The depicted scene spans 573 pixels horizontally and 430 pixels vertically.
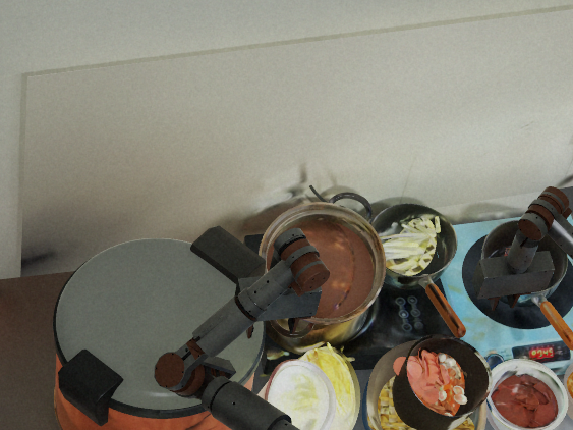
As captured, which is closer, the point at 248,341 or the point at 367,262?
the point at 248,341

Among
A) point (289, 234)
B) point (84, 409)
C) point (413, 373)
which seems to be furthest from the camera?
point (413, 373)

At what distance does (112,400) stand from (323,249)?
0.651m

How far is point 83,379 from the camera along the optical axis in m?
3.347

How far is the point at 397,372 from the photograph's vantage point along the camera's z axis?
12.300 ft

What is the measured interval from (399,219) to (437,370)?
37.1 cm

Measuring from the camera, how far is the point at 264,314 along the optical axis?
10.955 feet

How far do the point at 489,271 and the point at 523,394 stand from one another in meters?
0.329

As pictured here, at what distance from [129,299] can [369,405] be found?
56.4 centimetres

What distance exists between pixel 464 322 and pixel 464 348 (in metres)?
0.115

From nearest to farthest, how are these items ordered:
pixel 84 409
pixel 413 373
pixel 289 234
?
pixel 289 234 < pixel 84 409 < pixel 413 373

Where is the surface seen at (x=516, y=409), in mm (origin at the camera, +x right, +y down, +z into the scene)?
(467, 393, 3801)

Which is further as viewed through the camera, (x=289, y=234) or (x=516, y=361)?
(x=516, y=361)

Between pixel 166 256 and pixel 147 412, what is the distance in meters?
0.315

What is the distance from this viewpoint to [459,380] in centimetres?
379.1

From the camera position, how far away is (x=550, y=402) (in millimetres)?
3824

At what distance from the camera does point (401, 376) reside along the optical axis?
372.3 centimetres

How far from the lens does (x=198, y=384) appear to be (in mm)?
3268

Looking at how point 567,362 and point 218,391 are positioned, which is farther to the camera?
point 567,362

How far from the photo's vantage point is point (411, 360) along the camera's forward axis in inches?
147.84

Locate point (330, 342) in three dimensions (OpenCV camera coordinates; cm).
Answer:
(8.8, 25.8, 378.7)

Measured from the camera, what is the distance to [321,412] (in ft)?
11.937

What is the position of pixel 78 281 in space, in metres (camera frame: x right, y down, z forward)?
(-0.383, 0.123, 3.474)
